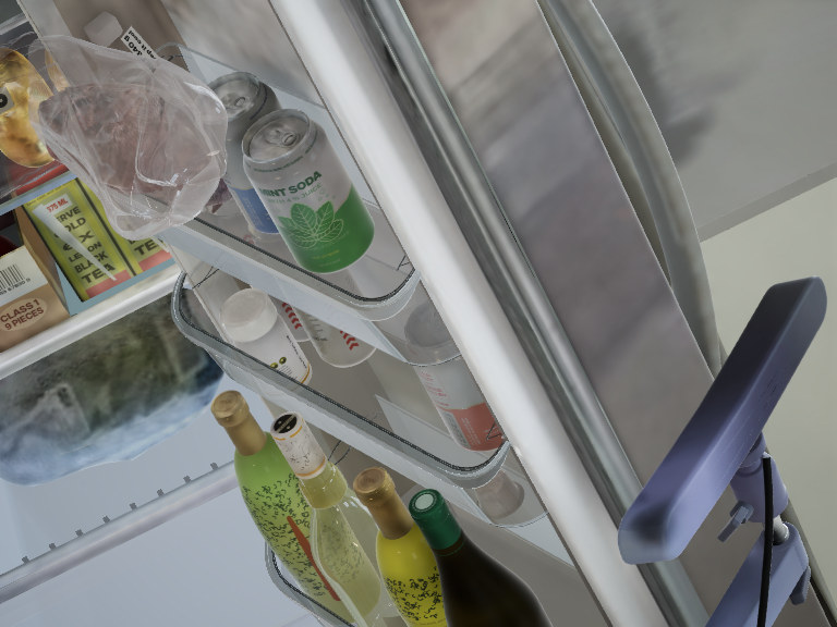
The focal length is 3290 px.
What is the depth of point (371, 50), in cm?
217.1
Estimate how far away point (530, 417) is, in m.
2.397
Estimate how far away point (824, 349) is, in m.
3.105
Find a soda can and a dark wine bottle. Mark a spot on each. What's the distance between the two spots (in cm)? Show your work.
Soda can: pixel (340, 220), depth: about 242.7 cm
Dark wine bottle: pixel (472, 582), depth: about 252.5 cm
Difference across the image: about 29.3 cm
Depth difference = 252.5 - 242.7 = 9.8 cm
Distance = sqrt(difference across the image^2 + depth difference^2) = sqrt(29.3^2 + 9.8^2) = 30.9 cm
